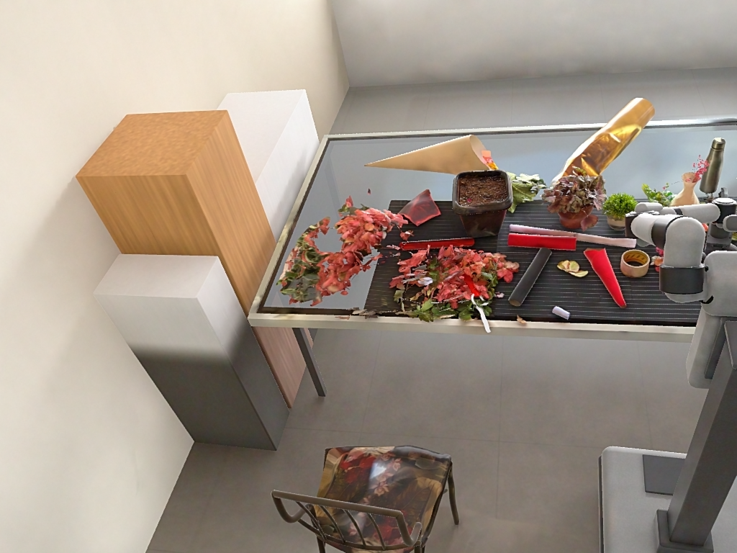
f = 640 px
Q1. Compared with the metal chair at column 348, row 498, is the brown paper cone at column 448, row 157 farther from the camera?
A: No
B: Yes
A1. B

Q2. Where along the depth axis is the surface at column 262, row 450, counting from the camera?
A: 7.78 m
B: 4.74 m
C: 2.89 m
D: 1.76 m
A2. C

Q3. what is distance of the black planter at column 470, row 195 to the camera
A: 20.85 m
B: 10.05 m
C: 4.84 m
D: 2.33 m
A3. D

